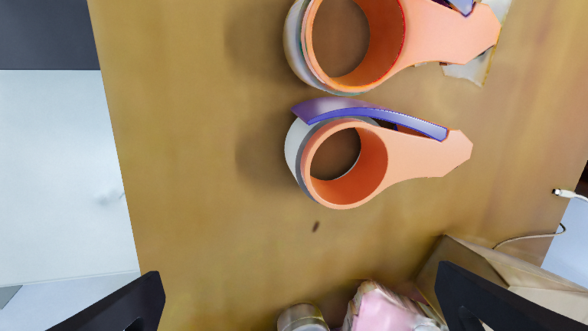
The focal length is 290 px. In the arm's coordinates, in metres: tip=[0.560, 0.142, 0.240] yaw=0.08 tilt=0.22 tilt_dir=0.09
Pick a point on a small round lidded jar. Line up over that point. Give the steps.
Small round lidded jar: at (295, 312)
Spot straight below the gripper: (253, 141)
Error right in the picture ≈ 0.028 m
Error up in the picture ≈ -0.211 m
Picture right, in the arm's axes = (cos(yaw), sin(yaw)) = (cos(0.08), sin(0.08)) = (0.997, 0.080)
Picture up, in the arm's axes = (-sin(yaw), cos(yaw)) = (-0.080, 0.997)
Move = error right · picture right + error up · picture up = 0.028 · (0.997, 0.080) + (-0.211) · (-0.080, 0.997) = (0.045, -0.208) m
Target = tip + move = (0.560, 0.142) + (0.045, -0.208) = (0.605, -0.066) m
Distance to move = √(0.045² + (-0.208)²) = 0.213 m
Lined up before the move (within 0.02 m)? 0.213 ≥ 0.02, so no
